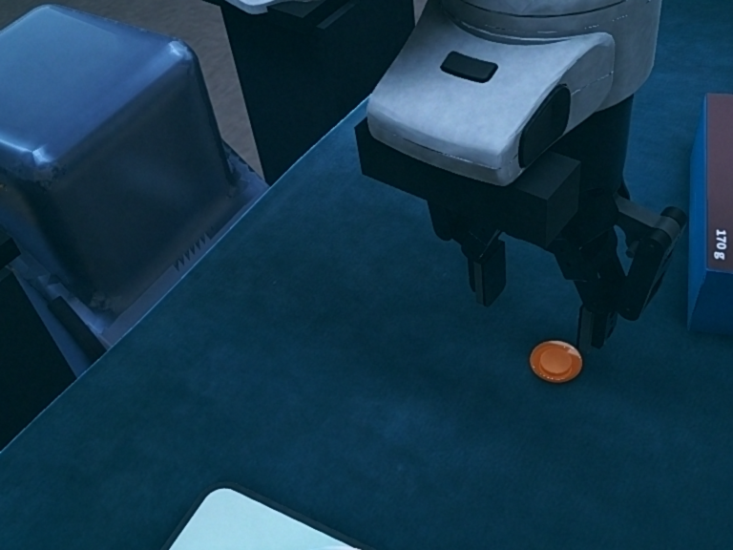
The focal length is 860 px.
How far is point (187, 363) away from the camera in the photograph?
53.9 centimetres

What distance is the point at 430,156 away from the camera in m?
0.317

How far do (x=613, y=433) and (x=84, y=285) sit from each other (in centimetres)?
48.2

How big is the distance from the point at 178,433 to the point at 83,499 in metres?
0.063

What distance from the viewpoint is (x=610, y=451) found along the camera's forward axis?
0.465 m

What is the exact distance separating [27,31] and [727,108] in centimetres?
60.7

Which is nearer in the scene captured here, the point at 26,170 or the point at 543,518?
the point at 543,518

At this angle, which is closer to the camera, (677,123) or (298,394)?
(298,394)

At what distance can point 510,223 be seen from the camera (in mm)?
330

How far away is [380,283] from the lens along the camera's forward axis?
568 millimetres

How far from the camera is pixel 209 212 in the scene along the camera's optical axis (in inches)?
33.25

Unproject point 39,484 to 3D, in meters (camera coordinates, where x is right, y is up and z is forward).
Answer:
(-0.188, -0.120, 0.491)

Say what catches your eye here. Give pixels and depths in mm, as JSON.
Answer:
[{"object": "orange disc", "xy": [550, 360], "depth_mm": 500}]

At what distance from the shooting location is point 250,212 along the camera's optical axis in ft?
2.067

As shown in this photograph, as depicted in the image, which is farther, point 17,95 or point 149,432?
point 17,95

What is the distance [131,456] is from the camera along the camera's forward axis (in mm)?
497

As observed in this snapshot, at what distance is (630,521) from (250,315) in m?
0.264

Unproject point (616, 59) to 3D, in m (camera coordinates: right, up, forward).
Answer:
(0.094, 0.081, 0.323)
